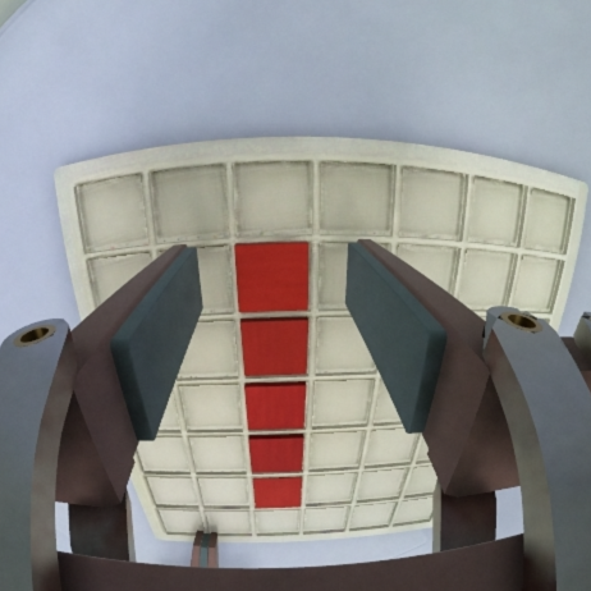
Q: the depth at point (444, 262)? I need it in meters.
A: It's roughly 0.141 meters from the lens.
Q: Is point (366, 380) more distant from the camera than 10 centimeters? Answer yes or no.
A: Yes
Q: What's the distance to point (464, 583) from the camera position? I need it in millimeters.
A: Close to 16 millimeters.
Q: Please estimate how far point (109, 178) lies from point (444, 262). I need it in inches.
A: It's about 5.1 inches.
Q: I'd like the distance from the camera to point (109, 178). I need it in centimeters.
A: It's roughly 11.8 centimeters from the lens.
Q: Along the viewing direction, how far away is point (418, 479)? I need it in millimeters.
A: It's about 184 millimeters away.
